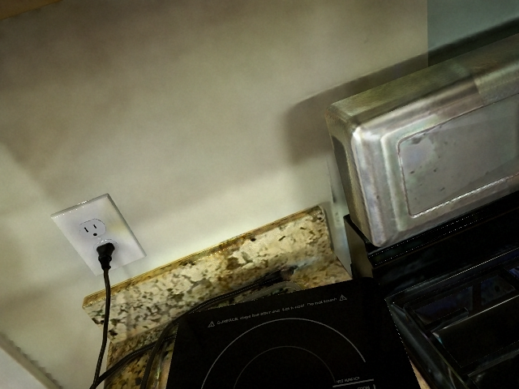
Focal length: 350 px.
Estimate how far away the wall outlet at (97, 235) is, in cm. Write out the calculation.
Actual size: about 8.2 cm
Edge pixels: (76, 249), (124, 219)
Size in the image = sqrt((124 - 76)^2 + (249 - 219)^2) = 57 px
Distance = focal length * actual size / size in the image = 350 * 8.2 / 57 = 50.4 cm
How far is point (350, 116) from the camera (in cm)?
39.5
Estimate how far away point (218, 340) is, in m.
0.474
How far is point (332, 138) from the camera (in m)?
0.446
